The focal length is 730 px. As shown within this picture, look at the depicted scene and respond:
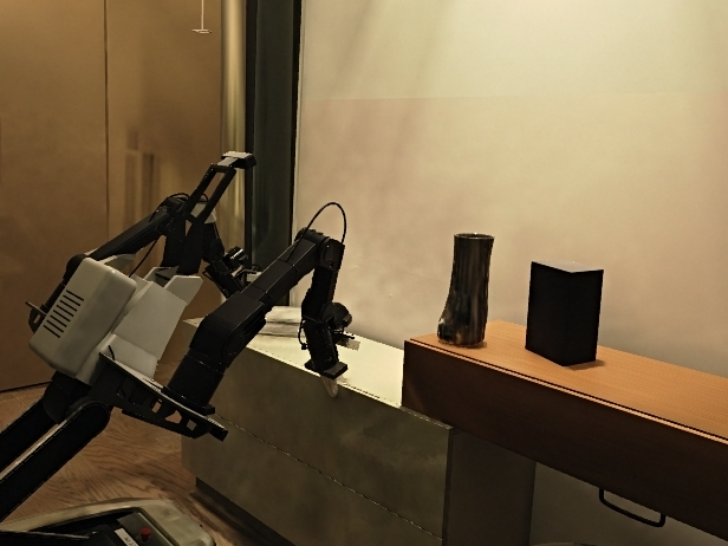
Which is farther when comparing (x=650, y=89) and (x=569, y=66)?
(x=569, y=66)

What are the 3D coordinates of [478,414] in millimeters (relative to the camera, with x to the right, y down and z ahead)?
(227, 282, 1472)

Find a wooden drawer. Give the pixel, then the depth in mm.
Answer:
[626,439], 1240 mm

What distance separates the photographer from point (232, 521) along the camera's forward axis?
219.4 centimetres

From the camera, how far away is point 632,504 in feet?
5.412

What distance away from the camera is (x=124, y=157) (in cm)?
332.2

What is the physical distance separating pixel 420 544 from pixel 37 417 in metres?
0.867

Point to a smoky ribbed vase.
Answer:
(469, 309)

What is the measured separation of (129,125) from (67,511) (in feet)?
6.732

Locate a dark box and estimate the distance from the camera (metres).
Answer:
[566, 335], 1.453 metres

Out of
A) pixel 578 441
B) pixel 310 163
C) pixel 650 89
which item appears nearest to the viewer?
pixel 578 441

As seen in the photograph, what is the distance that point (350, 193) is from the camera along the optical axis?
7.258ft

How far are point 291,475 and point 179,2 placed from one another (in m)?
2.417

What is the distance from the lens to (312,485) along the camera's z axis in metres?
1.869

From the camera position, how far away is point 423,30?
76.70 inches

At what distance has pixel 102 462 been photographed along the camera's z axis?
2531 mm

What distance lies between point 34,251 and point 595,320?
250.1 cm

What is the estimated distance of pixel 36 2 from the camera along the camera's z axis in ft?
9.690

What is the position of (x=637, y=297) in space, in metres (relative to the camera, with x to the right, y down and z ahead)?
(0.587, 0.052, 1.595)

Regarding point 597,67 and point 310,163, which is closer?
point 597,67
